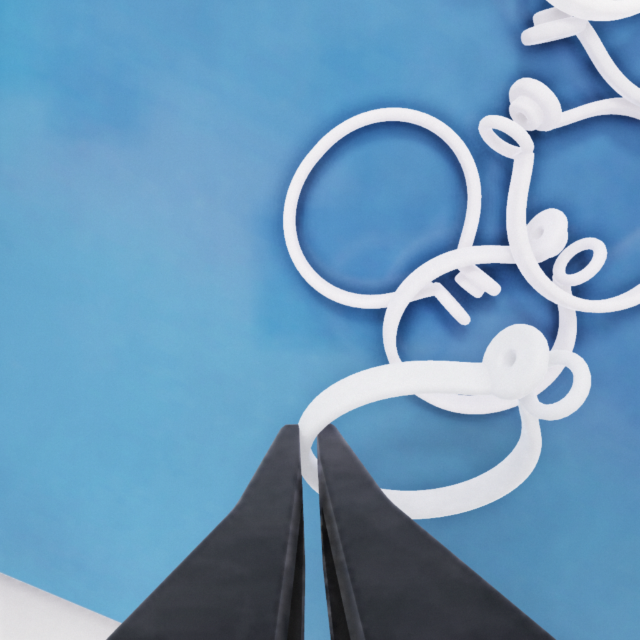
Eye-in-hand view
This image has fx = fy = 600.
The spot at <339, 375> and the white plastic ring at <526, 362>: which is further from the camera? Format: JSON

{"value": "spot at <339, 375>"}

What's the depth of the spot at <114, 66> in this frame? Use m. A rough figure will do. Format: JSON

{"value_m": 0.14}

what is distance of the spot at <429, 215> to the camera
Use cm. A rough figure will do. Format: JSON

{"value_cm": 14}

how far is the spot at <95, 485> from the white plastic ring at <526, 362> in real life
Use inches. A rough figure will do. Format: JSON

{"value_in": 5}

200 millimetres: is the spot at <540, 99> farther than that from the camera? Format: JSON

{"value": false}

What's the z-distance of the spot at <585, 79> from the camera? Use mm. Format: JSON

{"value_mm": 133}

